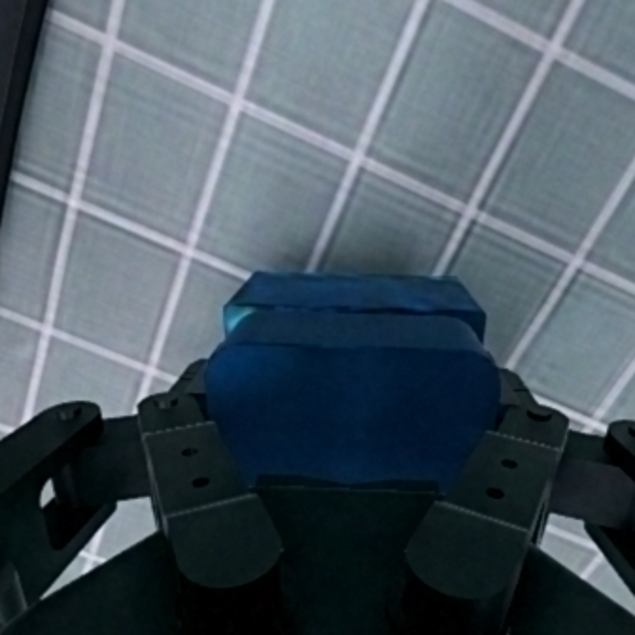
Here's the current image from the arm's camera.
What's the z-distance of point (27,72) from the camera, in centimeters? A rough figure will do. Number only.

16

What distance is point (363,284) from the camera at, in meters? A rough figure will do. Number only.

0.15

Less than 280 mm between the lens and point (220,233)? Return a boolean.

True

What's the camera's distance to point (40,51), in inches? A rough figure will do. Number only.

6

